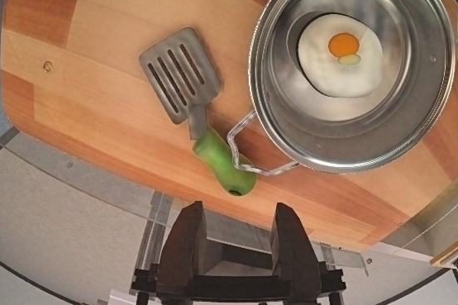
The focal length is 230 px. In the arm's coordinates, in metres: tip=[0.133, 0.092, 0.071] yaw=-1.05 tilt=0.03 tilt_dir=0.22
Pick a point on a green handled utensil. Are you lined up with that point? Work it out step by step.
Green handled utensil: pixel (208, 91)
Going straight down, the gripper lands at: (238, 177)
Gap right in the picture ≈ -0.014 m
Gap up in the picture ≈ 0.060 m
Picture right, in the arm's axes = (cos(yaw), sin(yaw)) = (cos(-1.05), sin(-1.05)) = (0.498, -0.867)
Picture up, in the arm's axes = (-sin(yaw), cos(yaw)) = (0.867, 0.498)
Move = gap right × picture right + gap up × picture up = -0.014 × (0.498, -0.867) + 0.060 × (0.867, 0.498) = (0.045, 0.042) m
Target = tip + move = (0.133, 0.092) + (0.045, 0.042) = (0.178, 0.134) m
Distance to move = √(0.045² + 0.042²) = 0.062 m
Lined up (within 0.02 m)? 0.062 ≥ 0.02, so no
